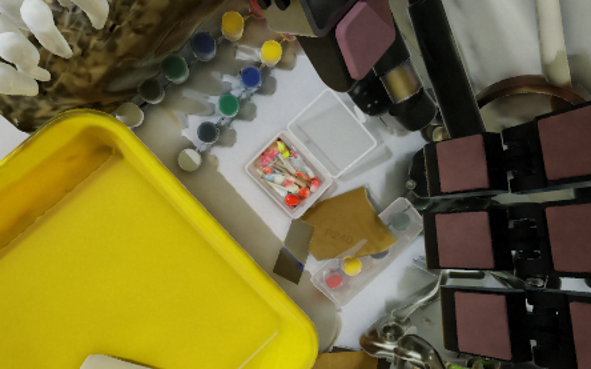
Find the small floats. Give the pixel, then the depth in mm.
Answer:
(284, 165), 304 mm

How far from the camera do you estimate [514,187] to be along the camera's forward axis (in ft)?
0.465

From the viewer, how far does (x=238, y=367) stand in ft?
1.035

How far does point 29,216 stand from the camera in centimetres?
26.3

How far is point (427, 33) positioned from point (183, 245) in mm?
266

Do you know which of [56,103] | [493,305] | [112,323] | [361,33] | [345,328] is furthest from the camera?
[345,328]

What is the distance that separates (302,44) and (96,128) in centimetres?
20.0

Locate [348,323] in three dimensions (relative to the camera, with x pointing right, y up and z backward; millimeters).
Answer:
(54, -144, -341)

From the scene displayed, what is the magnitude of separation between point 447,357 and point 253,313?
231 mm

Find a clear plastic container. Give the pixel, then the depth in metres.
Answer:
(344, 283), 0.313 metres

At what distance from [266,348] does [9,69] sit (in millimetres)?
294

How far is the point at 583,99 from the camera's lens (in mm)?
261

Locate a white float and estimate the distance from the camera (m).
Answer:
(20,55), 0.166 m

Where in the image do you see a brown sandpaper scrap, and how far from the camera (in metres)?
(358, 220), 0.317 metres

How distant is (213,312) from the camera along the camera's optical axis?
1.003 feet

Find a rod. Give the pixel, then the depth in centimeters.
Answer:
(562,79), 25.8 centimeters

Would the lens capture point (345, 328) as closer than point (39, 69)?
No

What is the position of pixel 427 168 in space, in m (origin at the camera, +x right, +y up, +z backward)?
(0.064, 0.008, -0.159)

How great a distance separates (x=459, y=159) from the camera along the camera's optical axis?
0.147 m

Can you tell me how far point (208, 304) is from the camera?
30.4cm

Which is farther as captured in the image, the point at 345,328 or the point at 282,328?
the point at 345,328

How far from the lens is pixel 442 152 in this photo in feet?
0.498
